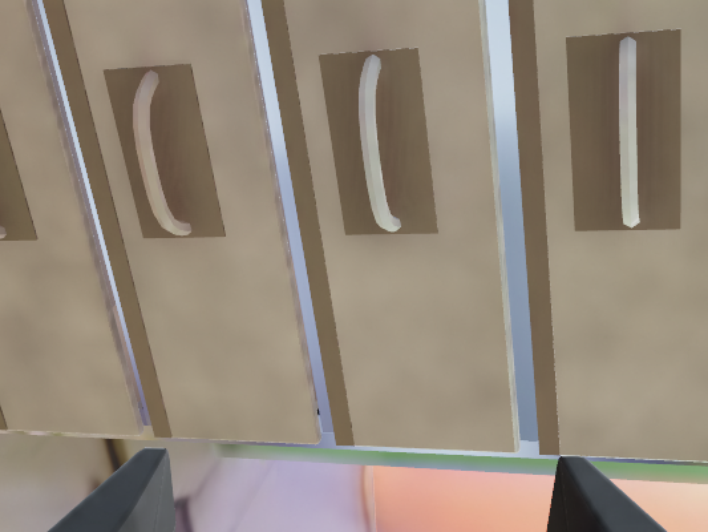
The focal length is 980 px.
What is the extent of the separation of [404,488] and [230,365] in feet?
2.04

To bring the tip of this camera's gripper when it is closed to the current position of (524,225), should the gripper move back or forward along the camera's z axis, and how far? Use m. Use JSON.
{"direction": "forward", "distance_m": 0.098}

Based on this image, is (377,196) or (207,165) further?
(207,165)

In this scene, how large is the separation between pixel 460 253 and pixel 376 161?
0.03 m

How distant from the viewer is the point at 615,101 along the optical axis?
19.7cm

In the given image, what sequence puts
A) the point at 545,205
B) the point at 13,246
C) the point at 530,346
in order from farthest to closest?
the point at 13,246, the point at 530,346, the point at 545,205

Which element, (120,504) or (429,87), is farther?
(429,87)

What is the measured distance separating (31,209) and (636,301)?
5.89 inches

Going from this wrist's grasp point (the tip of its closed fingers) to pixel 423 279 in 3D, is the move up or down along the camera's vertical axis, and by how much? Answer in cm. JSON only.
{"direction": "up", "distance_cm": 2.4}

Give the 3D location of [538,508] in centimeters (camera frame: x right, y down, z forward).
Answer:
(15.4, 20.3, 81.6)

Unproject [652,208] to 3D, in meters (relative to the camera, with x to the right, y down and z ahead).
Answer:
(0.063, -0.012, 0.205)

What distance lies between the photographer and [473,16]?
198mm

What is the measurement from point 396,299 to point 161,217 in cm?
5.8

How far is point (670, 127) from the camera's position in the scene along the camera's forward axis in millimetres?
197

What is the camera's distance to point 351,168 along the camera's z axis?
220 mm

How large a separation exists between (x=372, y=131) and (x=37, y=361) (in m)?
0.12

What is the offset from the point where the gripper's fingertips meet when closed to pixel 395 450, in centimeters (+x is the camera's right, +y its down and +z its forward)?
(1.0, 2.2, 14.2)

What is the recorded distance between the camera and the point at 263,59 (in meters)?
0.22

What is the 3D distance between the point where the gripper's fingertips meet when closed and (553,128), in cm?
11.1

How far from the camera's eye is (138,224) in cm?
24.3

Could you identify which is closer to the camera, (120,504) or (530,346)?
(120,504)

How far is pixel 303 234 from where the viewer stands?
0.756 feet

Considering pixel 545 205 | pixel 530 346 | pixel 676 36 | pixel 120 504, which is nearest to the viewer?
pixel 120 504

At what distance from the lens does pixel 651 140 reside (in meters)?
0.20

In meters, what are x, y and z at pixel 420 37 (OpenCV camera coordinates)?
(0.014, -0.047, 0.203)

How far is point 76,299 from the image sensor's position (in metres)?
0.26

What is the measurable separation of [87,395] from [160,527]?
171 millimetres
